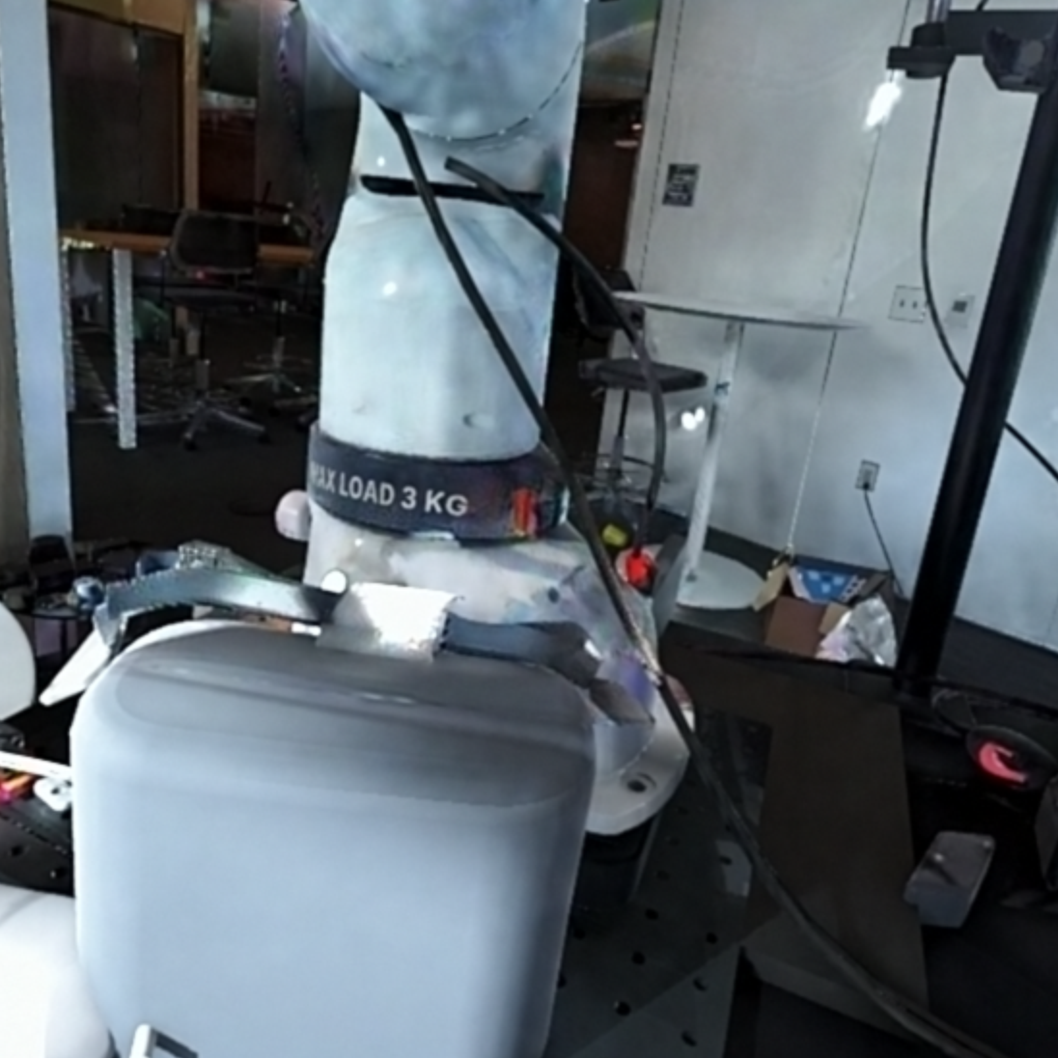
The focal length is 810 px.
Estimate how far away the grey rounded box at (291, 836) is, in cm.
24.4
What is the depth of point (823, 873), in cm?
38.8
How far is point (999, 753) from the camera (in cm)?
49.1
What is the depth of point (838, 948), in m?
0.324
